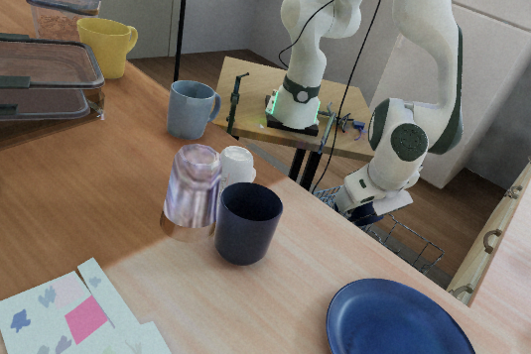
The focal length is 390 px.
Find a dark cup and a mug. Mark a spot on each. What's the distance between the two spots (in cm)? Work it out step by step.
Dark cup: at (240, 224), depth ≈ 50.3 cm
Mug: at (190, 113), depth ≈ 75.1 cm
Difference in the image plane ≈ 23.5 cm
Depth difference = 75.1 − 50.3 = 24.8 cm
Straight-line distance = √(difference in the image plane² + depth difference²) = √(23.5² + 24.8²) = 34.2 cm
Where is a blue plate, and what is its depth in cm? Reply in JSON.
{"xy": [402, 350], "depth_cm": 51.0}
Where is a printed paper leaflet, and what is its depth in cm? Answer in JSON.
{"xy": [59, 349], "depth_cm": 40.1}
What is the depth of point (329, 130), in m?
1.229
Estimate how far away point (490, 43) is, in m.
2.332
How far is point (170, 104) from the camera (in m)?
0.759
